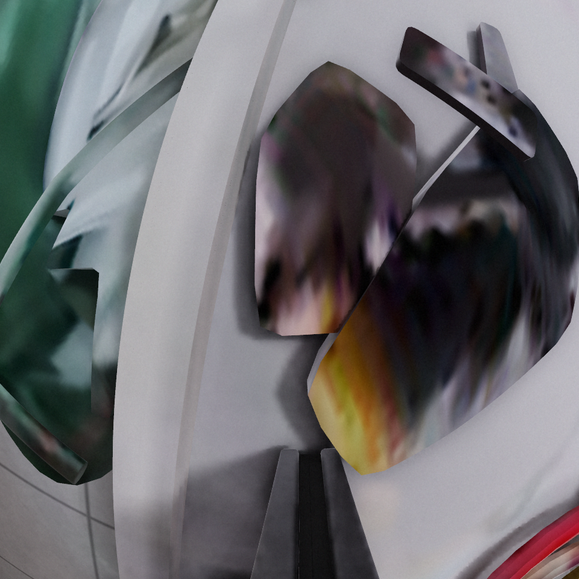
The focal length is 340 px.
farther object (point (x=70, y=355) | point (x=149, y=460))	point (x=70, y=355)
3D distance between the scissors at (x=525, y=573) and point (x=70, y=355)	22.9 cm
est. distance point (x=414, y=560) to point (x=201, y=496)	7.0 cm
